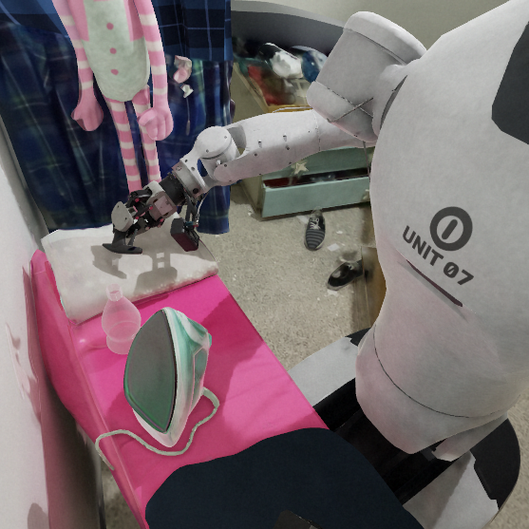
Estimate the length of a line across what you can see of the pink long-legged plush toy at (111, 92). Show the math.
Physical span ≈ 18.7 cm
Opposite edges: (78, 98), (167, 84)
Span in the image = √((167 - 78)² + (98 - 84)²) = 90 px
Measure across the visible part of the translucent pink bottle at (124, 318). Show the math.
Physical span ≈ 6.3 cm
Opposite edges: (101, 318), (140, 318)
Span in the image = 140 - 101 = 39 px
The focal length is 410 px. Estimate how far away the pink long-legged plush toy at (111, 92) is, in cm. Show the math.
Depth = focal length × physical span / span in the image = 410 × 18.7 / 90 = 85.2 cm
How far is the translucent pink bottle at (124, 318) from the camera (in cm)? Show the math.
Depth = focal length × physical span / span in the image = 410 × 6.3 / 39 = 66.2 cm
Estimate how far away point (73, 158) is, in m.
0.969
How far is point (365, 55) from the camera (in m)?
0.464
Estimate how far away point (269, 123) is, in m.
0.783
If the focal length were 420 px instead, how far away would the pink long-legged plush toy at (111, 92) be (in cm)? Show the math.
Depth = focal length × physical span / span in the image = 420 × 18.7 / 90 = 87.3 cm
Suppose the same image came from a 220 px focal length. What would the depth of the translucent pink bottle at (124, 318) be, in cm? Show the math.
Depth = focal length × physical span / span in the image = 220 × 6.3 / 39 = 35.5 cm
